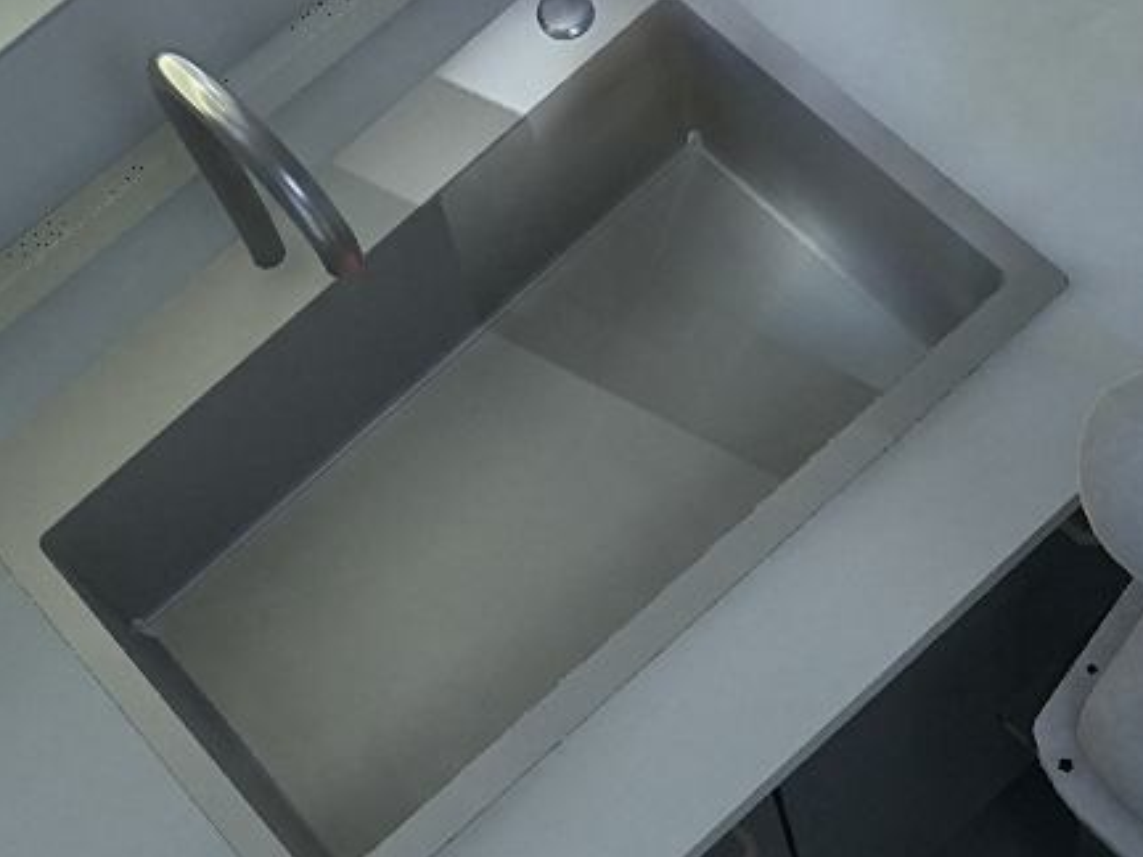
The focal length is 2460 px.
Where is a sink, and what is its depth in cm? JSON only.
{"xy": [334, 466], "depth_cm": 178.1}
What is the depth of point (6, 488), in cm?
162.8
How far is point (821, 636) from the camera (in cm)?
144.4
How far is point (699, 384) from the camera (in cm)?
173.3
